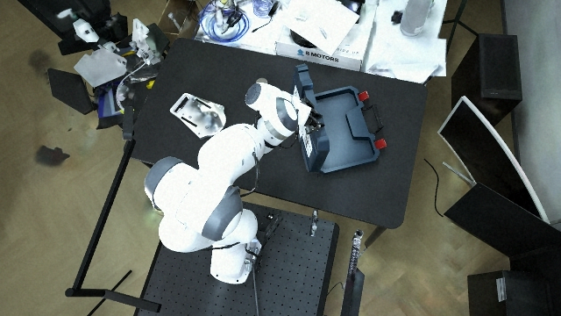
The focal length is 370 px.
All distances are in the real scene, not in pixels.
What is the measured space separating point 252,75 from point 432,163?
1.28 m

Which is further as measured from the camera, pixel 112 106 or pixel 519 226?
pixel 112 106

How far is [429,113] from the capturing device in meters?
2.43

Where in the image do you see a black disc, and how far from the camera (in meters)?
(299,41), 1.710 meters

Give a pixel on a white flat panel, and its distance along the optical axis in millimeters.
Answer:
(323, 24), 1660 millimeters

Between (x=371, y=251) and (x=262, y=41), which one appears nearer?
(x=262, y=41)

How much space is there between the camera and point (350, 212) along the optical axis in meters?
1.52

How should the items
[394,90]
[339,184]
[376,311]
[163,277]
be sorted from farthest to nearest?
[376,311] > [394,90] > [339,184] > [163,277]

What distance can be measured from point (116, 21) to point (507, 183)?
96.50 inches

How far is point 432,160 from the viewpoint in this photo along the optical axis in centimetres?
231.8

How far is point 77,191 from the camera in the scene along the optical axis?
248.6 centimetres

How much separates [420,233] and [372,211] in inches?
32.47

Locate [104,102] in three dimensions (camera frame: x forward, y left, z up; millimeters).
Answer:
(2071, 991, 314)

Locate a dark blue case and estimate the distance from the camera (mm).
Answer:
(348, 123), 1630 mm

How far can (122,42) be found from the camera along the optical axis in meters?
2.27

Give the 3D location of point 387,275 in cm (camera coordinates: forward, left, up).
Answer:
(210.7, -61.1, -67.1)

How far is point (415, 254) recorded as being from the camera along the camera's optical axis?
6.995 feet

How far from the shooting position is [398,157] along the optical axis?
5.193ft

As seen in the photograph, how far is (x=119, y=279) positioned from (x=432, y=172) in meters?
2.04

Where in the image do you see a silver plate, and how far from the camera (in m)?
(210, 119), 1.714 m

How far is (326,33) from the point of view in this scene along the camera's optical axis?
1.66 metres
